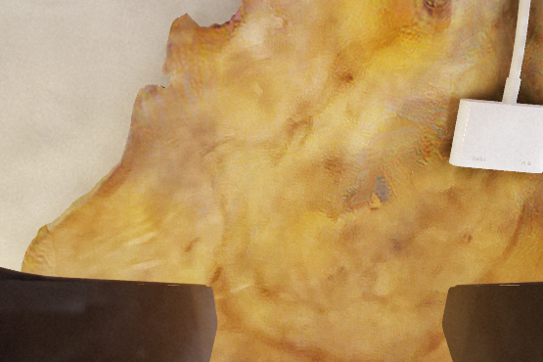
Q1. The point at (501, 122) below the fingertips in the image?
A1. no

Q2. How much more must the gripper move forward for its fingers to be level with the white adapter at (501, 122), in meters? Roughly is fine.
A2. 0.10 meters

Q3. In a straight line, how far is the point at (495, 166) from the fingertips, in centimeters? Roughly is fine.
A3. 12 centimeters

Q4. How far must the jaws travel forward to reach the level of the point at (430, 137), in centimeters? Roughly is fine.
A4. 11 centimeters

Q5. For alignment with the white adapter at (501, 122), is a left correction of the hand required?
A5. no

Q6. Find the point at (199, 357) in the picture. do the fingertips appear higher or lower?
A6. higher

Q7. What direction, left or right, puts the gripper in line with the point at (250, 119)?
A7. left

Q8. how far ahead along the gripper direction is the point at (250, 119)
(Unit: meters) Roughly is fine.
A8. 0.09 meters

